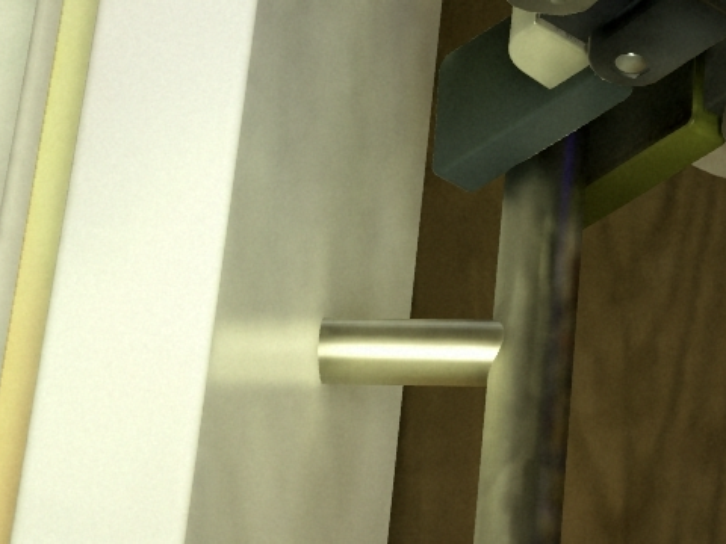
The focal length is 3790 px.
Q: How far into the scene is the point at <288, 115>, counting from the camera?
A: 51.1 centimetres
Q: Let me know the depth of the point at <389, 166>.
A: 60.8 centimetres
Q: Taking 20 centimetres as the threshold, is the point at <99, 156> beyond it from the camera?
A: Yes
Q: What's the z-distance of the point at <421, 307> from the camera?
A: 148.4 centimetres
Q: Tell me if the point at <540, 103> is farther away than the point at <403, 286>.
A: No
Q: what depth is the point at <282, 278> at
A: 50.8 centimetres
